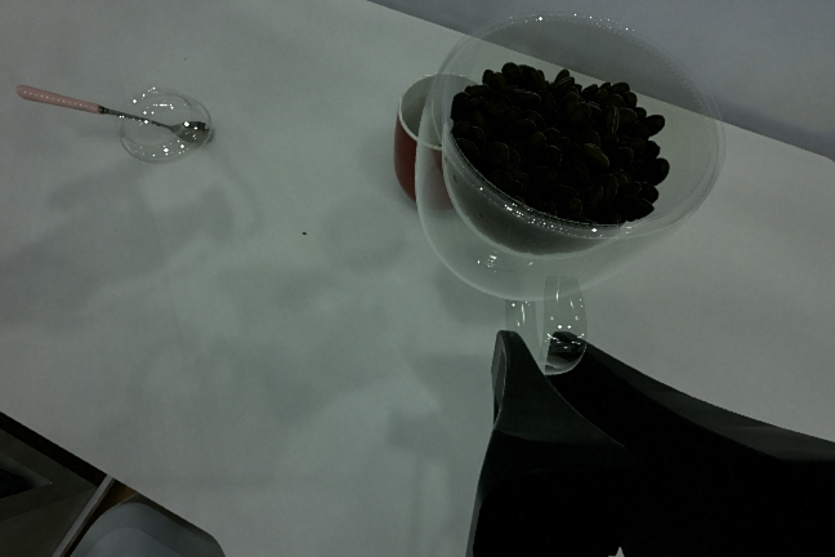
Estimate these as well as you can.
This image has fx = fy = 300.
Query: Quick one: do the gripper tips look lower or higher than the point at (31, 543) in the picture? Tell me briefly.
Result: In the picture, the gripper tips appear higher than the point at (31, 543).
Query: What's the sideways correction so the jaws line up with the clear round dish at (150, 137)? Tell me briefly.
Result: 33.9 centimetres to the left, roughly.
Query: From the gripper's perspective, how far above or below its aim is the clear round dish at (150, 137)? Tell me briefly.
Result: The clear round dish at (150, 137) is 9.8 centimetres up.
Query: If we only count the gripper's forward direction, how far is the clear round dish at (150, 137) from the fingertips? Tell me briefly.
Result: Estimated 25.9 centimetres.
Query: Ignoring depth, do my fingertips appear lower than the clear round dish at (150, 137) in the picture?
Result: Yes.
